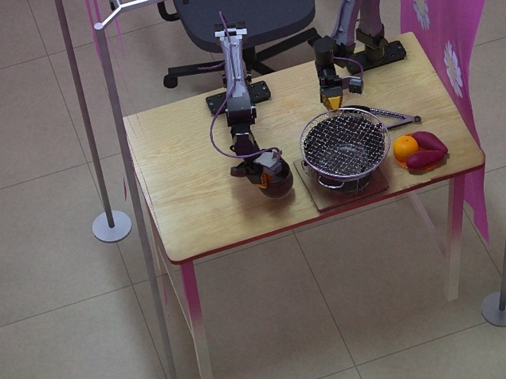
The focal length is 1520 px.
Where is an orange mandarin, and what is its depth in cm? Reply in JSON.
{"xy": [401, 149], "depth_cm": 455.2}
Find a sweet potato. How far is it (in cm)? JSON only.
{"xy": [421, 138], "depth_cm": 458.4}
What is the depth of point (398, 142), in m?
4.564
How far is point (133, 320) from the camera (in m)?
5.183
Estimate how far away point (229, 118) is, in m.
4.312
